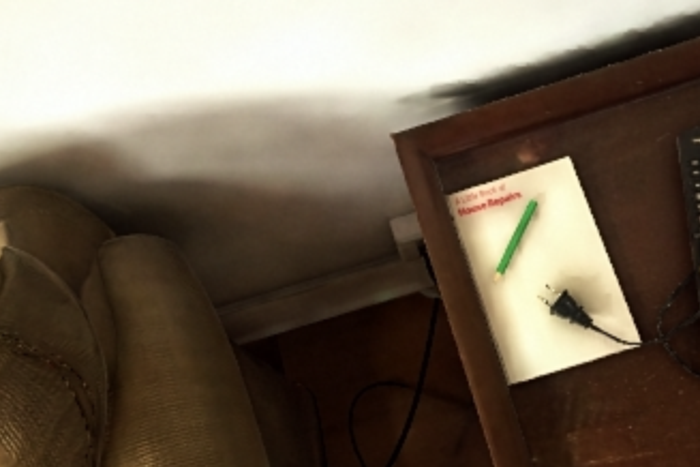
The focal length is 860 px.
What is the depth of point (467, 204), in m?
0.816
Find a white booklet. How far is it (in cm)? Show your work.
Pixel: (546, 249)
Edges: (512, 175), (575, 365)
Apparent span = sqrt((575 - 512)^2 + (365 - 175)^2) = 200 px
Actual span: about 18.6 cm
Depth = focal length * actual span / apparent span = 860 * 18.6 / 200 = 80.0 cm
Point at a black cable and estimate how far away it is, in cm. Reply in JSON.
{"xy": [570, 309], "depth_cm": 76.0}
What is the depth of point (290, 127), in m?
0.847
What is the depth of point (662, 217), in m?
0.801
